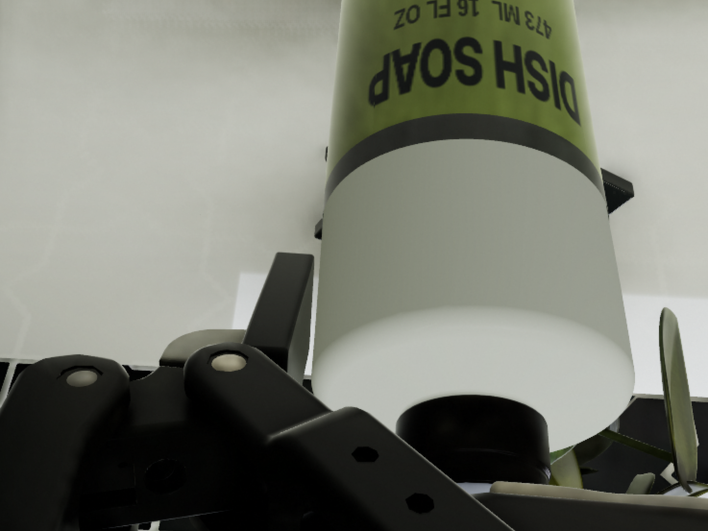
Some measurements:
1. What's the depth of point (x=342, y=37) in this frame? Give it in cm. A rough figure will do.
Approximately 20 centimetres.
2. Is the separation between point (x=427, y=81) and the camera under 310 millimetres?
Yes.
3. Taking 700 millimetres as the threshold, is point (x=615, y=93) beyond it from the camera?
No.
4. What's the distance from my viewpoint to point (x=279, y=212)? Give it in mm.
Approximately 397 millimetres.
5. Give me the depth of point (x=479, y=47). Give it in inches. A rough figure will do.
Approximately 7 inches.
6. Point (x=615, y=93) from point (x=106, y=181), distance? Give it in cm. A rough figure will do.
Approximately 23 centimetres.
